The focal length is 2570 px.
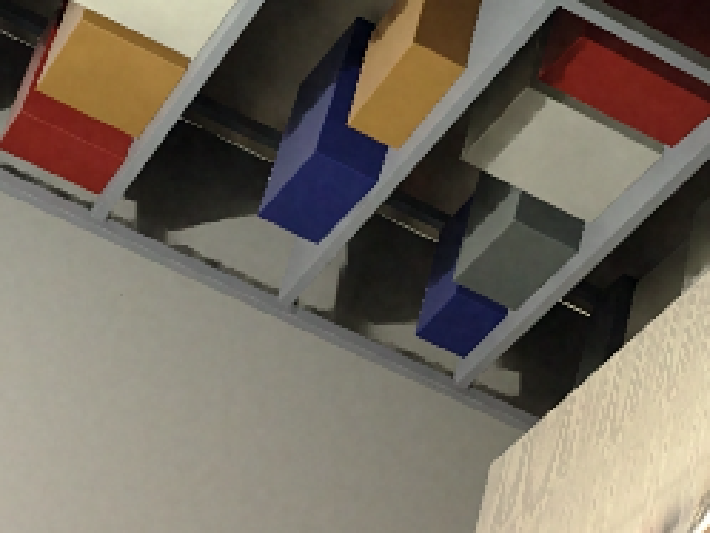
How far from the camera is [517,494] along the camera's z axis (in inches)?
167.00

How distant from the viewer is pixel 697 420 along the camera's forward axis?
3.669m

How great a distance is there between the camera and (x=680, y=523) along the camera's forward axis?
11.693 ft

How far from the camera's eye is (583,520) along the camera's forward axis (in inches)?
154.09

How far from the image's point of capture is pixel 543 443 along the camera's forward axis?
13.896 feet
